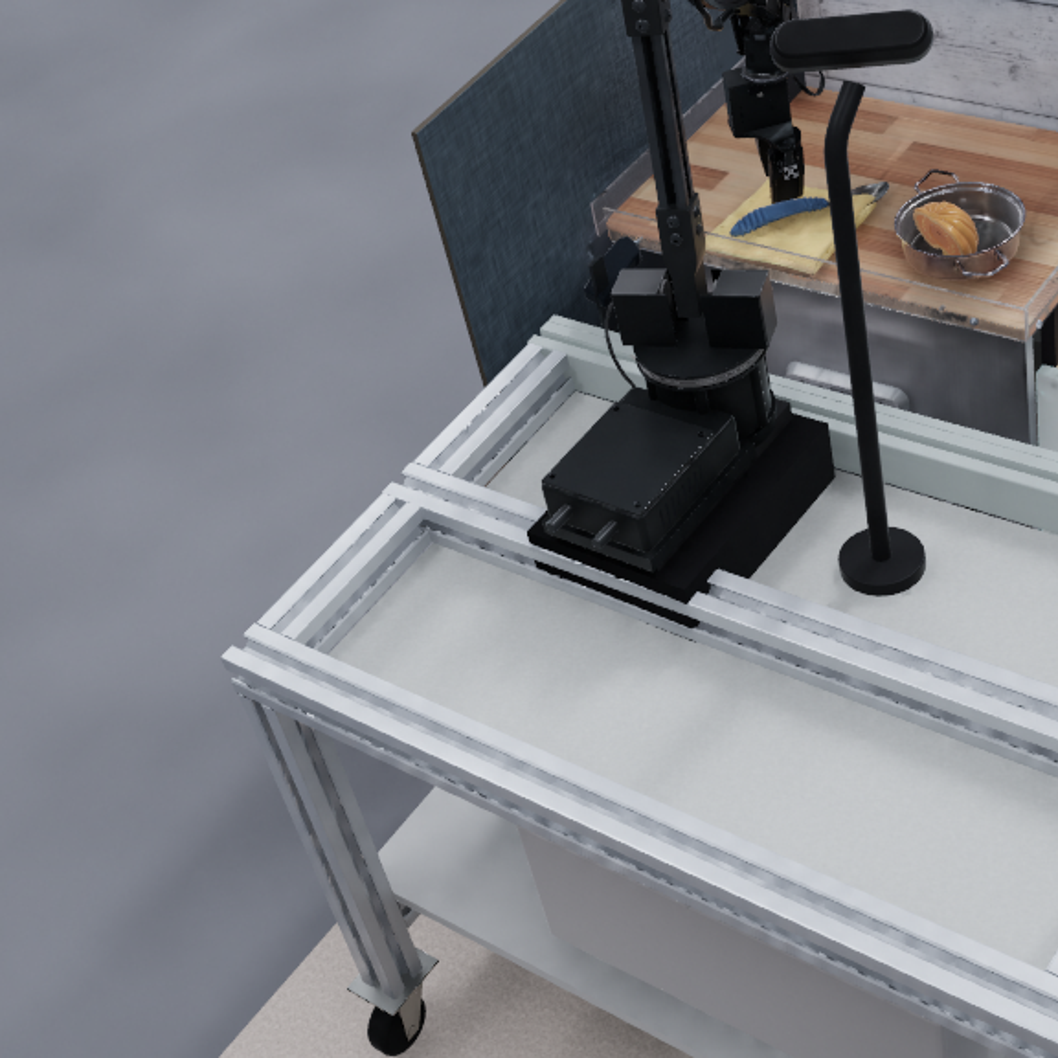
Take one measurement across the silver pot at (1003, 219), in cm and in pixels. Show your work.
Physical size: about 9.7 cm
Edge pixels: (898, 212), (1017, 246)
Size in pixels = sqrt((1017 - 898)^2 + (246 - 212)^2) = 124 px
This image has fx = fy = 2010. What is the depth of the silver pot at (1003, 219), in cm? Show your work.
Depth = focal length * physical size / size in pixels = 2010 * 9.7 / 124 = 157.2 cm
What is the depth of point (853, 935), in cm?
117.5
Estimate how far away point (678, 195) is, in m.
1.361
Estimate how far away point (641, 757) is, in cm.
136.6
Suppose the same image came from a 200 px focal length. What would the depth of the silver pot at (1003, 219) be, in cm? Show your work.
Depth = focal length * physical size / size in pixels = 200 * 9.7 / 124 = 15.6 cm
